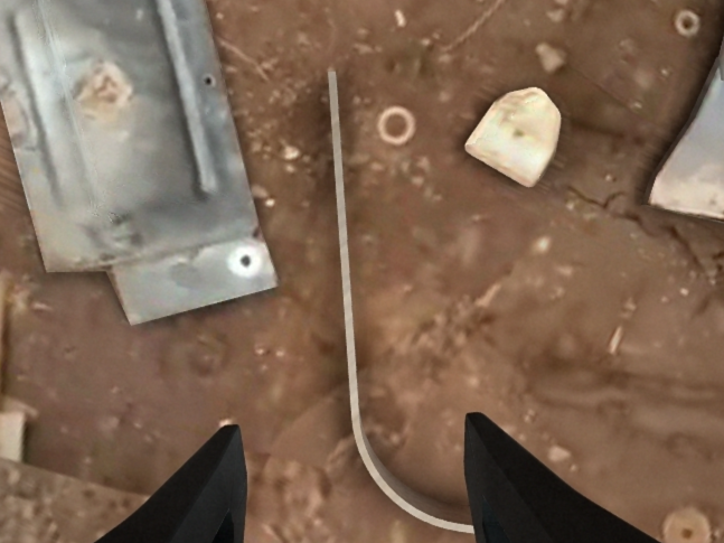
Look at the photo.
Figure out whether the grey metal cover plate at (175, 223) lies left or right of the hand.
left

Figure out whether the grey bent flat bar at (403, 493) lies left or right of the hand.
right

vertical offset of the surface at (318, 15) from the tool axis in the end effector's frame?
2.3 inches up

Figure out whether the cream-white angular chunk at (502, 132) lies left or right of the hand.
right

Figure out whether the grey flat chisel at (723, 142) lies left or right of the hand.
right

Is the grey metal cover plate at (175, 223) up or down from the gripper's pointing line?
down

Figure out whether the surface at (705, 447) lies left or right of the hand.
right

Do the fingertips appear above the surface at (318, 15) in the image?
no

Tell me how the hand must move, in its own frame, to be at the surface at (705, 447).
6.2 inches right / 4.4 inches down / 4.7 inches forward

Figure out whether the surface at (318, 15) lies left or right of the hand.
left

